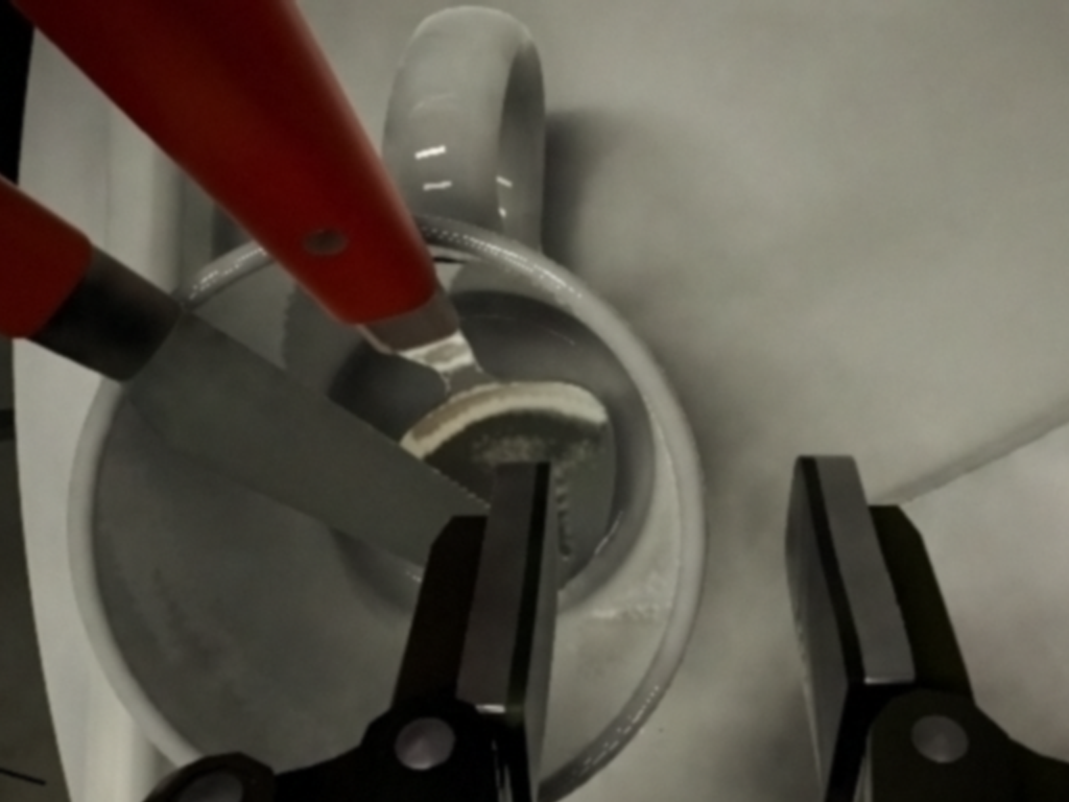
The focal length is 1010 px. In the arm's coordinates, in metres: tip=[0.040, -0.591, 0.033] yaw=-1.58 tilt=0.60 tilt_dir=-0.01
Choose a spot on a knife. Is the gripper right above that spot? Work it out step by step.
Knife: pixel (224, 412)
Spot straight below the gripper: (667, 475)
Error right in the picture ≈ -0.060 m
Error up in the picture ≈ 0.010 m
Picture right, in the arm's axes = (cos(yaw), sin(yaw)) = (cos(-1.58), sin(-1.58)) = (-0.009, -1.000)
Picture up, in the arm's axes = (-sin(yaw), cos(yaw)) = (1.000, -0.009)
Move = error right × picture right + error up × picture up = -0.060 × (-0.009, -1.000) + 0.010 × (1.000, -0.009) = (0.011, 0.060) m
Goal = tip + move = (0.040, -0.591) + (0.011, 0.060) = (0.051, -0.531) m
Distance to move = √(0.011² + 0.060²) = 0.061 m
Lined up (within 0.02 m)? 0.061 ≥ 0.02, so no
